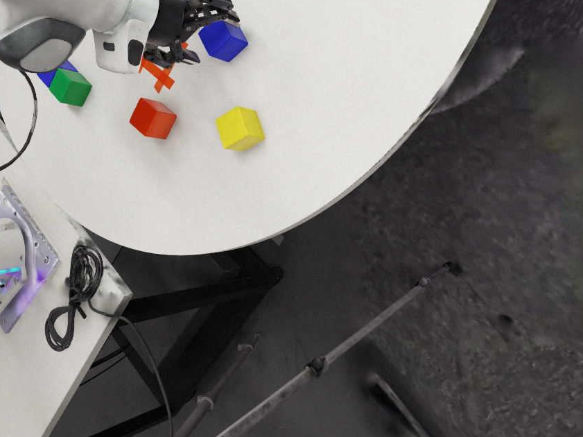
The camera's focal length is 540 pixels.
[request] Give an estimate of the distance between the yellow cube at pixel <239, 129> and the green cube at pixel <70, 93>.
[A] 21 cm
[B] 11 cm
[C] 42 cm
[reply] C
[request] What depth would a depth sensor at the camera report for the yellow cube at pixel <239, 129>?
[A] 8 cm
[B] 17 cm
[C] 80 cm
[D] 37 cm
[reply] C
[request] What's the distance to the surface at <211, 3> from the camera position?
[A] 74 cm
[B] 132 cm
[reply] A
[request] Give me the range from the camera to the green cube at pixel <70, 93>.
[A] 64 cm
[B] 40 cm
[C] 102 cm
[reply] C
[request] At what distance from the camera does the red cube at pixel <148, 114> appear?
[A] 90 cm
[B] 19 cm
[C] 42 cm
[reply] A
[request] Who's farther from the camera here, the surface at <363, 115> or the surface at <88, 225>?
[A] the surface at <363, 115>
[B] the surface at <88, 225>
[reply] B
[request] What is the depth value of the surface at <53, 18>?
[A] 122 cm
[B] 60 cm
[C] 30 cm
[D] 15 cm
[reply] B
[request] checking depth order, the surface at <5, 44> or the surface at <431, 244> nearer the camera?
[A] the surface at <431, 244>
[B] the surface at <5, 44>
[reply] B
